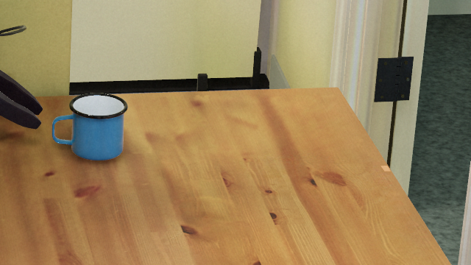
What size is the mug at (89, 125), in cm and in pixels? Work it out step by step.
True span ≈ 11.0 cm
Endpoints: (53, 121), (123, 129)
Span in pixels = √((123 - 53)² + (129 - 121)²) = 70 px
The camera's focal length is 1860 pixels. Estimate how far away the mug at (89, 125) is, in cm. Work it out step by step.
Distance from the camera = focal length × true span / span in pixels = 1860 × 11.0 / 70 = 292.3 cm
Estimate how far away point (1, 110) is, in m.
2.830
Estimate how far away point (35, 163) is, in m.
2.871
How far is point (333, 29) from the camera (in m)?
4.319
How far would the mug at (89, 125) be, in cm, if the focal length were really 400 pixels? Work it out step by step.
Distance from the camera = focal length × true span / span in pixels = 400 × 11.0 / 70 = 62.9 cm
